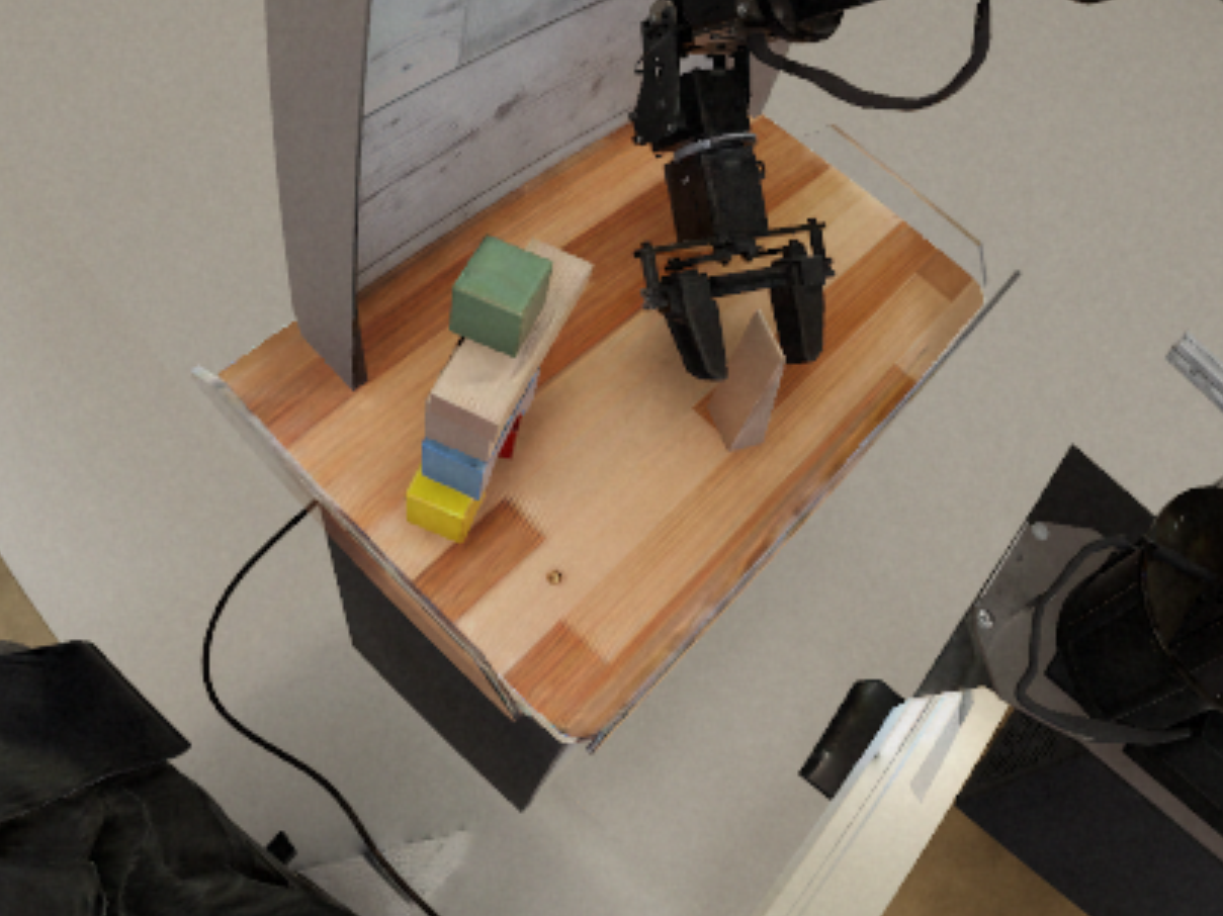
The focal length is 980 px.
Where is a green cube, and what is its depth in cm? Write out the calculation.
Location: (481, 307)
Edge pixels: (479, 342), (518, 248)
Span in pixels = sqrt((518 - 479)^2 + (342 - 248)^2) = 102 px
Actual span: about 3.9 cm
Depth = focal length * actual span / span in pixels = 980 * 3.9 / 102 = 37.5 cm
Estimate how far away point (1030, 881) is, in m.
0.809
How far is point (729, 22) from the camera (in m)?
0.379
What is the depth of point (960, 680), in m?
0.424
